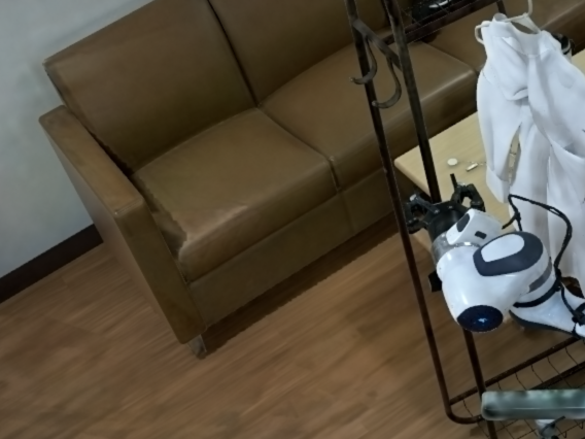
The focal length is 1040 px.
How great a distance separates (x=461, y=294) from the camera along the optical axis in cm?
163.4

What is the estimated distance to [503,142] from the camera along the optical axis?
2255 mm

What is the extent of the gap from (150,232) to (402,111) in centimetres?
90.6

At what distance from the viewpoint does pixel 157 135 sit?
11.555ft

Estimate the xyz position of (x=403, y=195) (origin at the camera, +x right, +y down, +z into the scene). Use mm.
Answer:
(374, -82, 3503)

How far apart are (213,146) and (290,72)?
0.42 m

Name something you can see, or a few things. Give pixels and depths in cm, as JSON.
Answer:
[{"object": "clothes rack", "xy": [469, 6], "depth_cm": 175.3}]

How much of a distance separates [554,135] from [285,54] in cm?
176.7

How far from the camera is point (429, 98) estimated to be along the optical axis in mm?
3347

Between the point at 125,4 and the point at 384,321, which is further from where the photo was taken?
the point at 125,4

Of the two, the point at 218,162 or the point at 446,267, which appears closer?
the point at 446,267

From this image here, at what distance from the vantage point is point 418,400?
306.2 cm

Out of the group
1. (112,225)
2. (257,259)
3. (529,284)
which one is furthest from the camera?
(257,259)

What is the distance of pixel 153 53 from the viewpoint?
344.0 cm

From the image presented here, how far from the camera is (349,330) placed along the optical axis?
3332 millimetres

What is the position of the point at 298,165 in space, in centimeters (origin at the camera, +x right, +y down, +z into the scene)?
(1.8, -17.1, 327.6)

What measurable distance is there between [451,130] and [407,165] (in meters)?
0.19

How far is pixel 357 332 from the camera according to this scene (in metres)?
3.32
